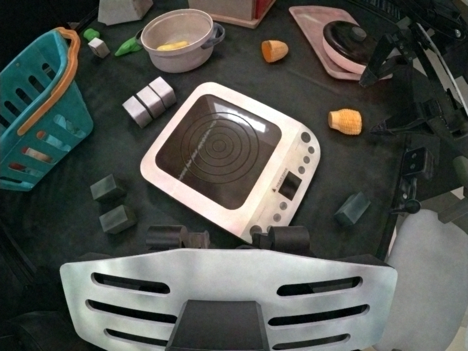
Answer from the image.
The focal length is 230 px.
- How far is the round container located at (192, 23) laterally from where the fingertips are? No need to be exact.
- Just about 0.07 metres left.
- How far is the small rectangular block located at (119, 217) laterally from where the fingertips are? No need to be exact.
- Just about 0.13 metres left.
- How far is the point at (201, 151) laterally from where the fingertips are? No need to be exact.
- Just about 0.03 metres left.
- How far is the cookware located at (362, 50) laterally from where the fingertips are? No need to be exact.
- Just about 0.21 metres right.
- How far is the white toy stove located at (204, 171) laterally from where the fingertips are? No need to be exact.
- Just about 0.03 metres left.
- How far is the point at (368, 81) laterally from where the fingertips are? No need to be exact.
- Just about 0.18 metres right.
- How far does the TCP still need to travel forward to reach the level of the cookware located at (362, 50)? No need to be exact.
- About 0.09 metres.
